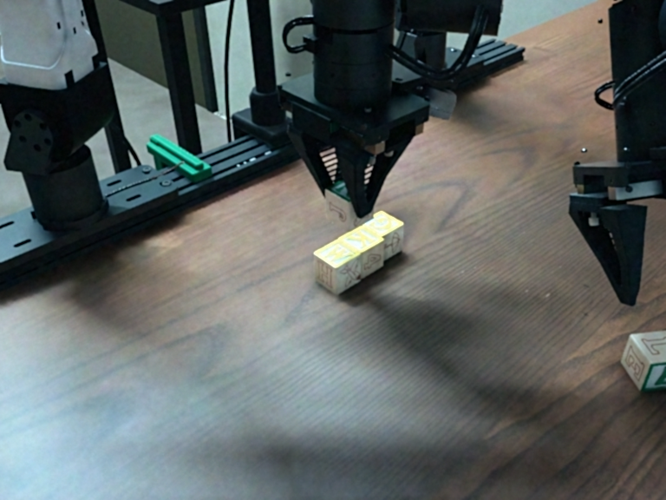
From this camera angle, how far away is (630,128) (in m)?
0.442

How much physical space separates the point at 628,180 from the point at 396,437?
0.227 metres

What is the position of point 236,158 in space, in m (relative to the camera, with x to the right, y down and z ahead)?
(-0.107, -0.102, 0.737)

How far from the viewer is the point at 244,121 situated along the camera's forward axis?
775 millimetres

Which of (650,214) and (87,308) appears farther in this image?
(650,214)

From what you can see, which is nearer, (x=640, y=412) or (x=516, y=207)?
(x=640, y=412)

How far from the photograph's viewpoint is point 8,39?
1.670 ft

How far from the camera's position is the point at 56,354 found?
52.3cm

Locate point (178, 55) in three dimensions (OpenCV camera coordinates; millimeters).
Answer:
(-326, -408, 1397)

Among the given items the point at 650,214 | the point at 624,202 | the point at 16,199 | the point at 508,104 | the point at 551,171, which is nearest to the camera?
the point at 624,202

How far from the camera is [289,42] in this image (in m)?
2.128

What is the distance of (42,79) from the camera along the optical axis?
20.31 inches

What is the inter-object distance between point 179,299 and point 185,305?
10 millimetres

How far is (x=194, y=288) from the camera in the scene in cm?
58.5

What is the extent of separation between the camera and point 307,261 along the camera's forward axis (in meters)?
0.614

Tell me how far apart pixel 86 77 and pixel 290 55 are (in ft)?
5.537

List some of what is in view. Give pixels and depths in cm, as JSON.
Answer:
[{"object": "block", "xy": [343, 208], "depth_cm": 53.0}]

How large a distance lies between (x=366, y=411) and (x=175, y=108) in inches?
45.34
